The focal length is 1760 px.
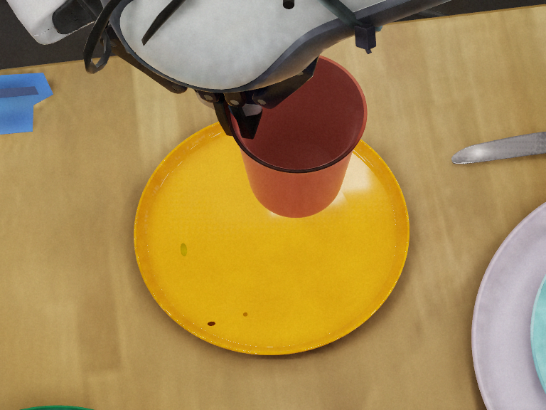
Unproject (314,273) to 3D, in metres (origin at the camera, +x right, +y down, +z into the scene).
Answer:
(0.027, 0.044, 1.122)

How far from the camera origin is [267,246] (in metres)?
1.132

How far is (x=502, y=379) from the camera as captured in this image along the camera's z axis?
1.085m

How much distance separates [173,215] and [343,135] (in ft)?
0.475

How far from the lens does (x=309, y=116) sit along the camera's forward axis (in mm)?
1075

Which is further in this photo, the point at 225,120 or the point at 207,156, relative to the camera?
the point at 207,156

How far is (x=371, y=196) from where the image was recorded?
1.148m

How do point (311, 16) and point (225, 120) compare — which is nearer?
point (311, 16)

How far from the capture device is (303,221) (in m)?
1.140

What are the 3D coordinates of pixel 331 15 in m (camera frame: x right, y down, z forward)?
(0.023, -0.075, 0.691)

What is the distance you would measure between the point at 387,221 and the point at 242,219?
0.310 ft

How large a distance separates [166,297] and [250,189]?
0.094 meters

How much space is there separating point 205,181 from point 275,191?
0.129m

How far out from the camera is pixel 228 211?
1145 mm

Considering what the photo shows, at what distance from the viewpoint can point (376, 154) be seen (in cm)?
115.4

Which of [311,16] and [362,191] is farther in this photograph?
[362,191]

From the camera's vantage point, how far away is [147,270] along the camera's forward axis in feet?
3.685
